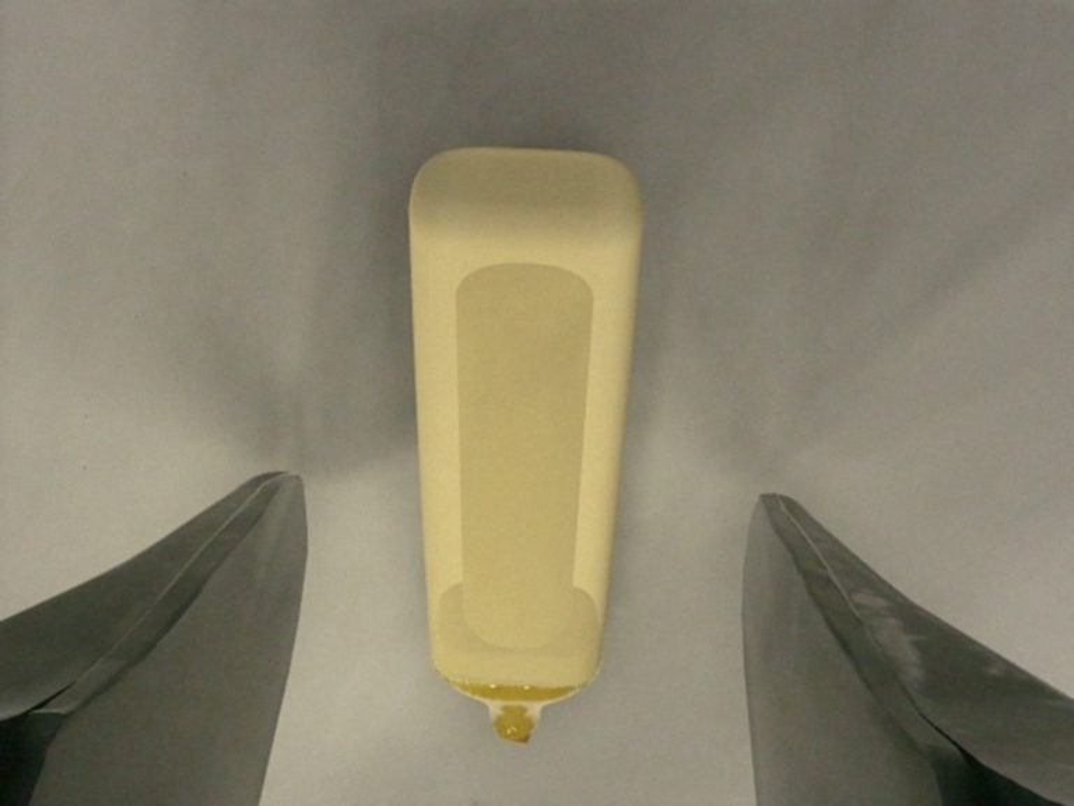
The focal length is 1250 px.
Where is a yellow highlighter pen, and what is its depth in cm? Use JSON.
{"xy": [508, 556], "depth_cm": 14.6}
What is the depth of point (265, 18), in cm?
11.3
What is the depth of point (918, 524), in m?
0.163
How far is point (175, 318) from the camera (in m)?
0.141
